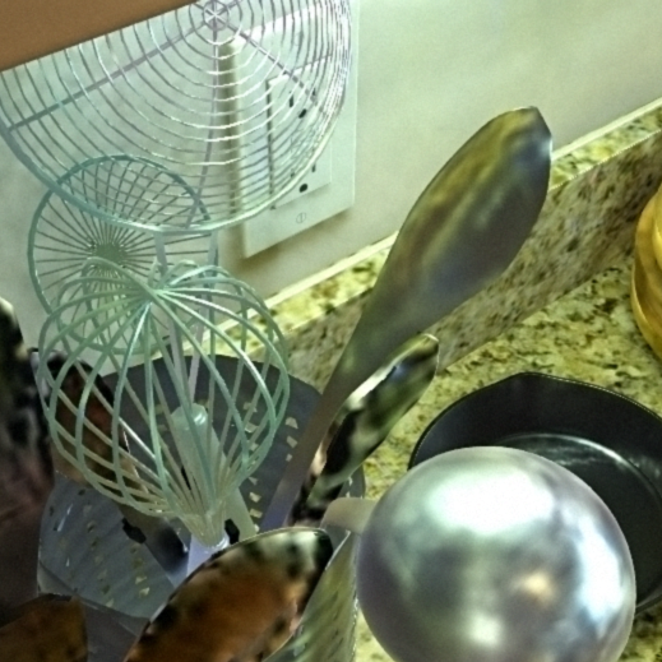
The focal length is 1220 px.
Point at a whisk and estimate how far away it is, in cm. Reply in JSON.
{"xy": [202, 546], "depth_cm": 43.6}
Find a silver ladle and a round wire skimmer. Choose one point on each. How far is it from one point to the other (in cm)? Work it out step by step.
Silver ladle: pixel (532, 588), depth ≈ 34.1 cm
Round wire skimmer: pixel (267, 204), depth ≈ 43.6 cm
Offset in the image plane ≈ 15.0 cm
Depth offset = 43.6 − 34.1 = 9.5 cm
Straight-line distance = √(offset in the image plane² + depth offset²) = √(15.0² + 9.5²) = 17.8 cm
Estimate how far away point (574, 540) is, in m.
0.351
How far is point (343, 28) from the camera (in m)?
0.436
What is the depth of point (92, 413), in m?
0.401
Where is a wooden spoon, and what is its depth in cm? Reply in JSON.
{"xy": [237, 616], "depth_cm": 35.4}
